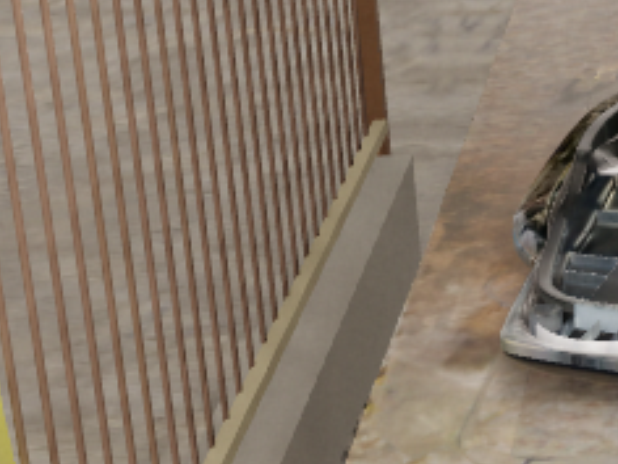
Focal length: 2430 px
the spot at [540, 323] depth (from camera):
2.35 metres.
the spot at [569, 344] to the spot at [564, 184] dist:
0.36 metres.
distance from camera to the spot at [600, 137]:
2.68 metres.
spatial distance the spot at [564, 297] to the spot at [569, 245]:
0.14 metres.
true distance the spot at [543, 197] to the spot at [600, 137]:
0.09 metres.
